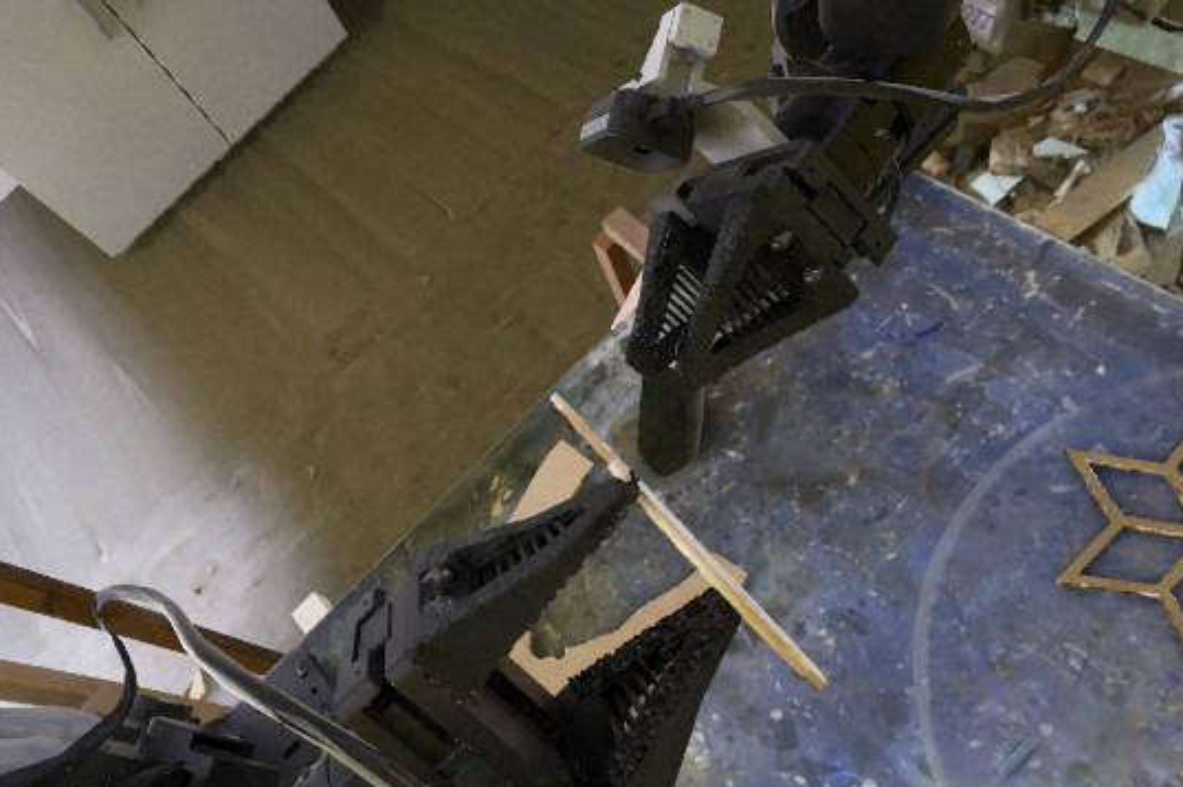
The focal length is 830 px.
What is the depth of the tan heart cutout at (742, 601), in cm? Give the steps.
Physical size ≈ 8.6 cm
Opposite edges: (641, 494), (823, 687)
Size in pixels = √((823 - 641)² + (687 - 494)²) = 265 px
Depth = focal length × physical size / size in pixels = 830 × 8.6 / 265 = 26.9 cm
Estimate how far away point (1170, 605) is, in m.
0.448
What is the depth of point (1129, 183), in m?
1.407
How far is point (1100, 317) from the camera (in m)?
0.528
